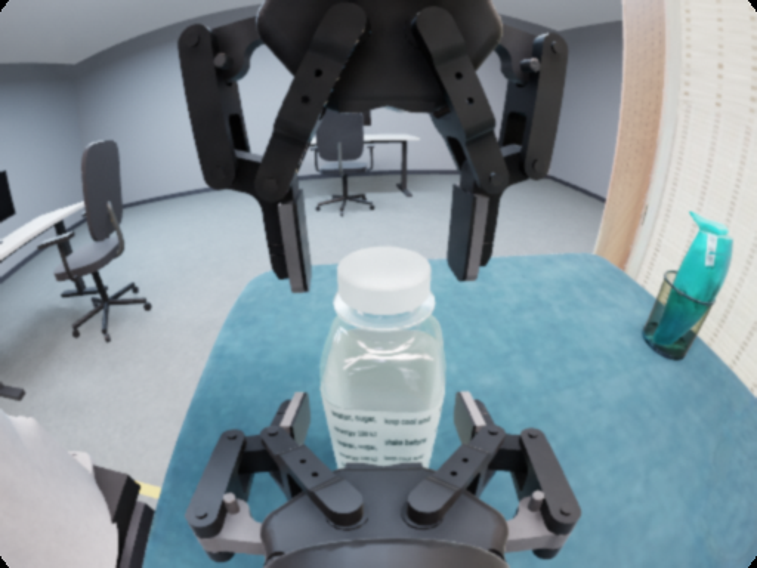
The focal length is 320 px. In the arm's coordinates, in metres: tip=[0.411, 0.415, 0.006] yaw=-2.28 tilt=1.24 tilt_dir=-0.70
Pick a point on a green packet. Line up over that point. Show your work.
Green packet: at (694, 275)
Going straight down, the gripper lands at: (382, 467)
Error right in the picture: about 0.377 m
Error up in the picture: about 0.102 m
Picture right, in the arm's axes = (cos(yaw), sin(yaw)) = (cos(-2.28), sin(-2.28)) = (-0.651, -0.759)
Picture up, in the arm's axes = (-sin(yaw), cos(yaw)) = (0.759, -0.651)
Move = error right * picture right + error up * picture up = 0.377 * (-0.651, -0.759) + 0.102 * (0.759, -0.651) = (-0.168, -0.353) m
New position = tip + move = (0.411, 0.415) + (-0.168, -0.353) = (0.243, 0.062) m
Distance to move = sqrt((-0.168)^2 + (-0.353)^2) = 0.391 m
Lined up before moving (within 0.02 m)? 0.391 >= 0.02, so no
